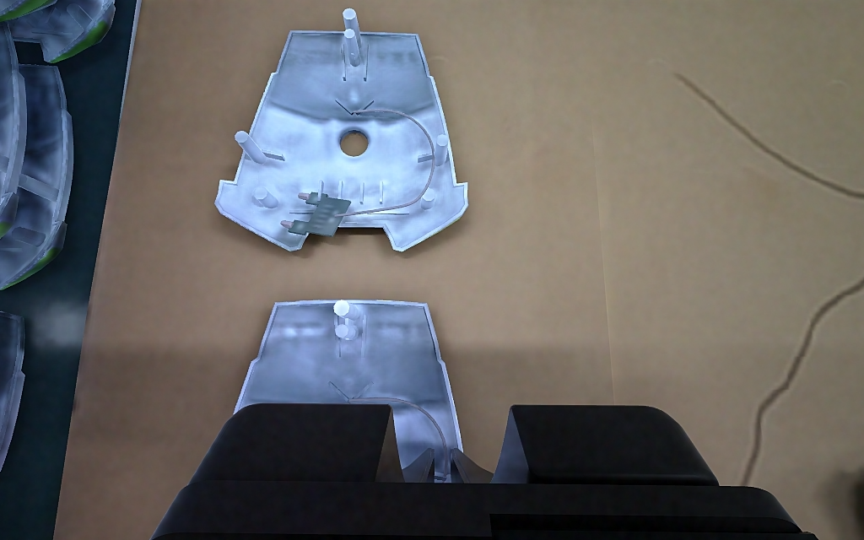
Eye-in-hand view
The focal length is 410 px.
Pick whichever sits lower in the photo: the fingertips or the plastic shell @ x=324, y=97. The fingertips.
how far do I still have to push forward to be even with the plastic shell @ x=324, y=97 About 11.0 centimeters.
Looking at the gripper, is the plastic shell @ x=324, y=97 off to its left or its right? Left.
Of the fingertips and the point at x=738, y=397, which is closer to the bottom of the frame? The fingertips.
